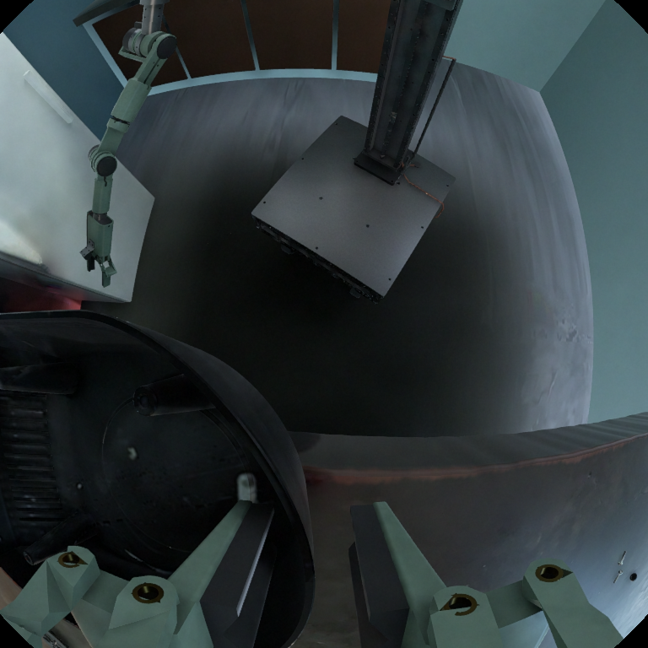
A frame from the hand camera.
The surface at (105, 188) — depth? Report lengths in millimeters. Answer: 513
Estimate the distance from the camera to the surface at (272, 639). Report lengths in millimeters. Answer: 62
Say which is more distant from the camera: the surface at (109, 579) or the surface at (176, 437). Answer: surface at (176, 437)
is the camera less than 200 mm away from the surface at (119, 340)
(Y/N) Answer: Y
